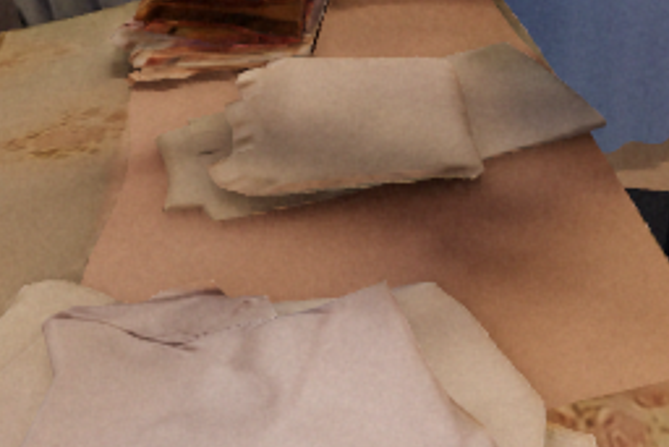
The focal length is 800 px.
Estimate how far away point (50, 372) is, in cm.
61.3
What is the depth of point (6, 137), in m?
1.028
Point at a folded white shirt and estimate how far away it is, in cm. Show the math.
Location: (322, 108)
Opposite edges: (233, 131), (467, 109)
Span in the image = √((467 - 233)² + (131 - 109)²) = 235 px
Actual span ≈ 25.8 cm
Depth = focal length × actual span / span in the image = 800 × 25.8 / 235 = 87.8 cm
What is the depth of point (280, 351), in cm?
53.1
